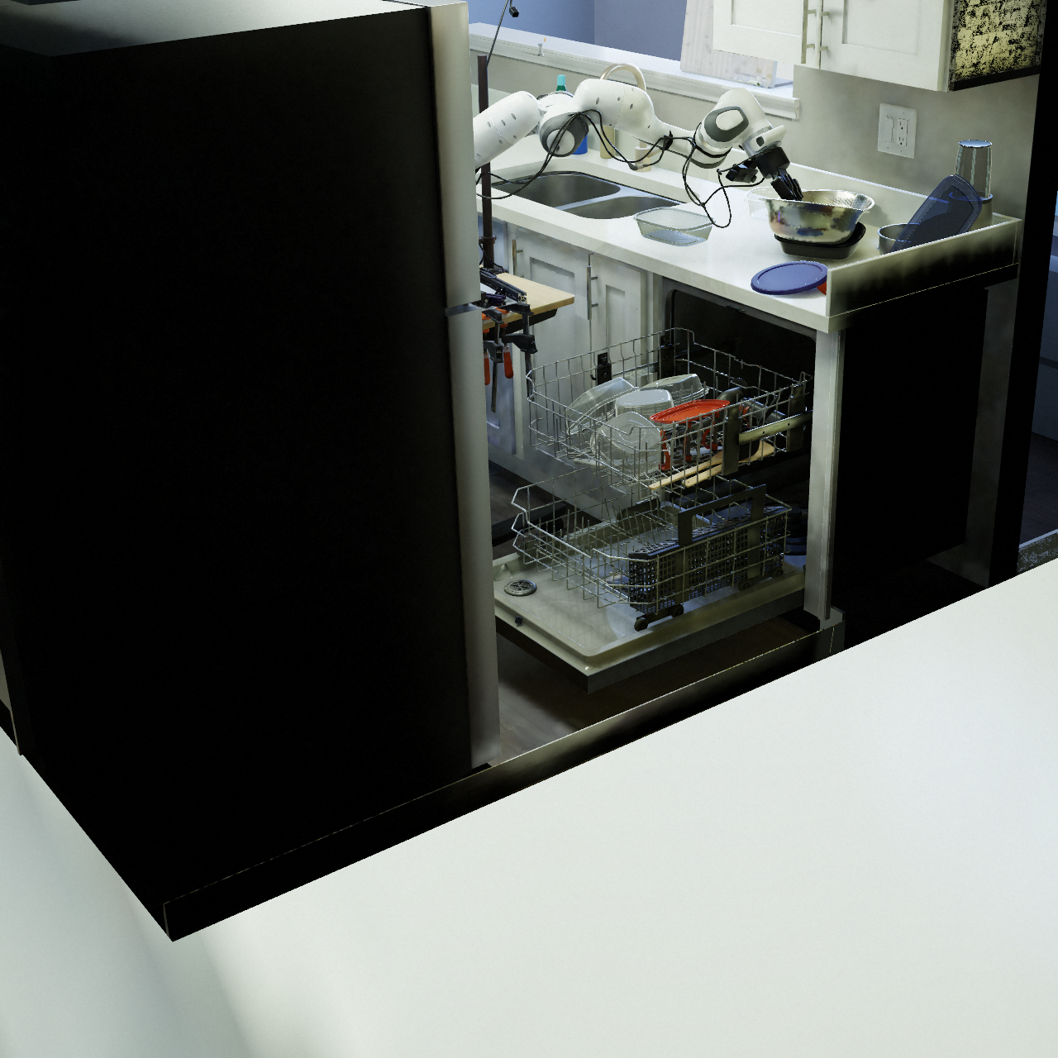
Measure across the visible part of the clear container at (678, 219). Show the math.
Actual size ≈ 20.9 cm
Opposite edges: (633, 217), (709, 234)
Size in the image = √((709 − 633)² + (234 − 217)²) = 78 px
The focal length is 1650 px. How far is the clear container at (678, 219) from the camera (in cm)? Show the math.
Distance = focal length × actual size ÷ size in the image = 1650 × 20.9 ÷ 78 = 442.1 cm
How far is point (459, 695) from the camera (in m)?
3.552
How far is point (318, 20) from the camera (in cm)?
285.6
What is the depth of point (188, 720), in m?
3.139
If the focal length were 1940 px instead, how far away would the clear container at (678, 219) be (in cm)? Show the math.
Distance = focal length × actual size ÷ size in the image = 1940 × 20.9 ÷ 78 = 519.8 cm
